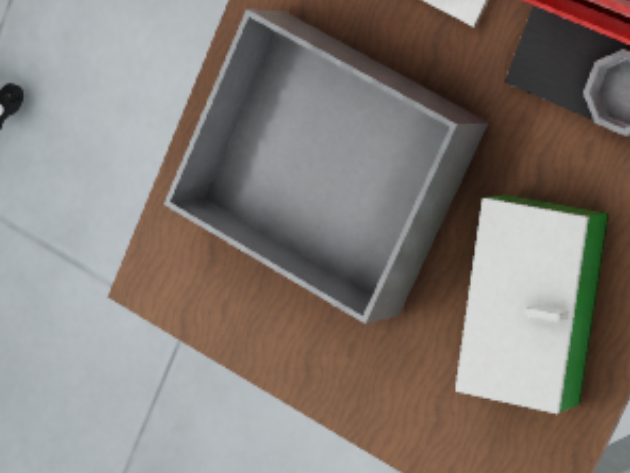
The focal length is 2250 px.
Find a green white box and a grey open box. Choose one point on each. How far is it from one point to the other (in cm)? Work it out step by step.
Green white box: pixel (539, 350), depth ≈ 153.2 cm
Grey open box: pixel (345, 209), depth ≈ 162.8 cm
Difference in the image plane ≈ 16.6 cm
Depth difference = 162.8 - 153.2 = 9.6 cm
Straight-line distance = √(difference in the image plane² + depth difference²) = √(16.6² + 9.6²) = 19.2 cm
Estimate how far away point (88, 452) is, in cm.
281.5
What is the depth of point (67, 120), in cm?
278.1
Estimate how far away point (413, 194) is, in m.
1.605
